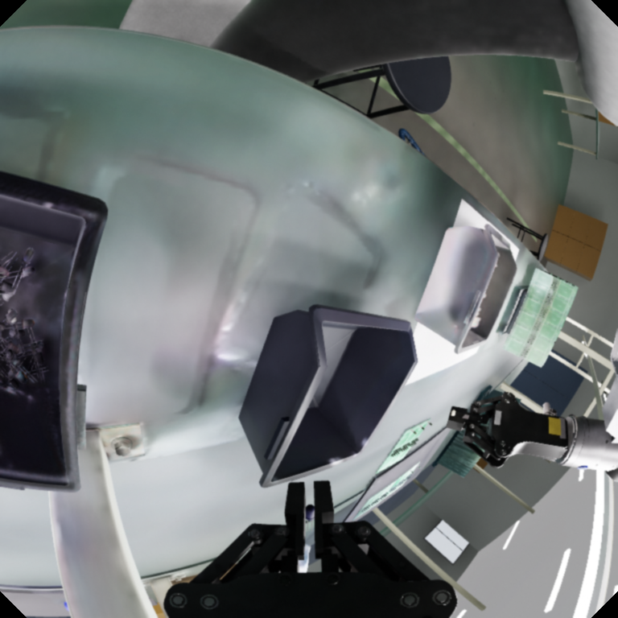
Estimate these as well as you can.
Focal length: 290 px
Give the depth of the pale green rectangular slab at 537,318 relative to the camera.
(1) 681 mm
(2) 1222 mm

(1) 681 mm

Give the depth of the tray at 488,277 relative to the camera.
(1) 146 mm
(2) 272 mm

(2) 272 mm

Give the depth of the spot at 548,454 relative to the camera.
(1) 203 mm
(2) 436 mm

(1) 203 mm

